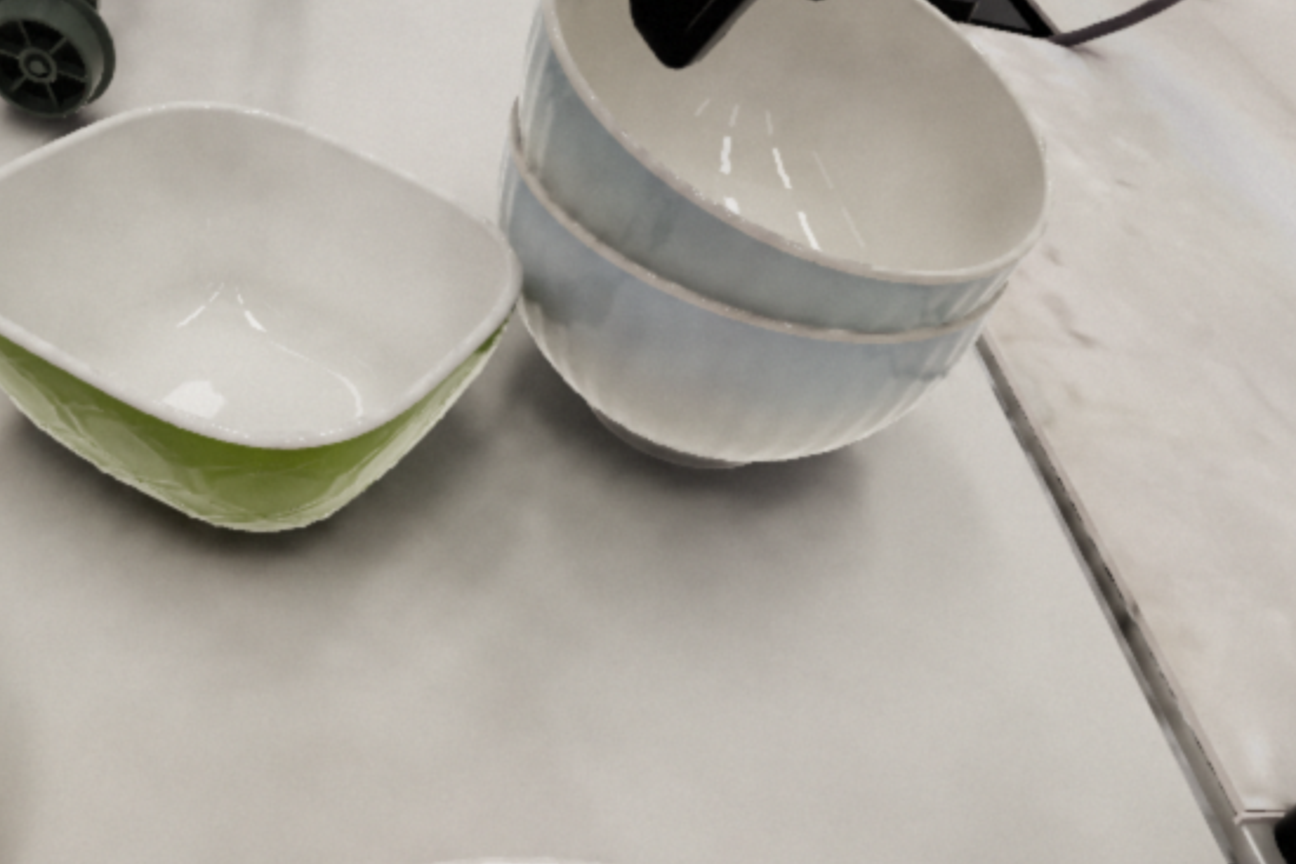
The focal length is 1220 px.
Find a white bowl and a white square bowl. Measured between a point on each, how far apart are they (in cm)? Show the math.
White bowl: pixel (807, 391), depth ~ 24.8 cm
White square bowl: pixel (248, 234), depth ~ 29.2 cm
Difference across the image ~ 13.3 cm
Depth difference = 29.2 - 24.8 = 4.4 cm
Straight-line distance = sqrt(difference across the image**2 + depth difference**2) = sqrt(13.3**2 + 4.4**2) = 14.0 cm
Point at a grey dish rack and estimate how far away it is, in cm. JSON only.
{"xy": [50, 57], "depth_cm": 32.5}
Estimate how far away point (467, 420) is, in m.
0.298
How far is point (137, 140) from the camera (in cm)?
27.1
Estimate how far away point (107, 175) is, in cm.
26.8
